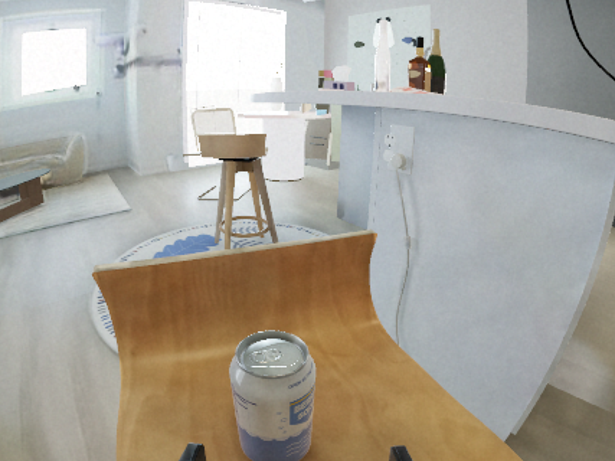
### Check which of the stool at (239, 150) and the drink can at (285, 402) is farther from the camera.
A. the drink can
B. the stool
B

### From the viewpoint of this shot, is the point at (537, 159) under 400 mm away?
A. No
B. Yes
A

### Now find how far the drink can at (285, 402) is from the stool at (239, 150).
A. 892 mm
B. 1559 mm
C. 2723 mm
B

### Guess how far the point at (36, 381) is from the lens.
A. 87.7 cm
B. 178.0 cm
A

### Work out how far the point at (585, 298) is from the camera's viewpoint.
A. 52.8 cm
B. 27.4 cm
A

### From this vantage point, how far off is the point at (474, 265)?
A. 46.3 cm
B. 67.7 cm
B

